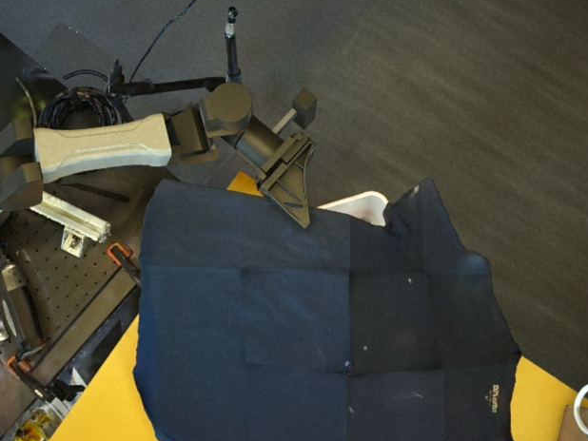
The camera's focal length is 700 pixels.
Going straight from the spot at column 90, row 291 to the black cable coil @ column 77, row 93 covers 0.4 m.
Going straight from the spot at column 576, row 144 to the spot at column 443, row 128 covers 0.4 m.
Going straight from the spot at column 358, row 36 to the spot at column 178, row 385 covers 1.4 m.
Going straight from the spot at column 280, row 80 to the spot at column 501, row 17 covers 0.7 m.
The range from the camera to the spot at column 443, row 128 is 2.1 m.
Ranking the spot at column 576, row 144 and the black cable coil @ column 77, row 93 by depth, the farther comes out as the spot at column 576, row 144.
The distance from the camera to the spot at column 358, row 36 is 2.1 m.
The distance between the camera and the spot at column 178, row 385 comes out to 1.1 m.
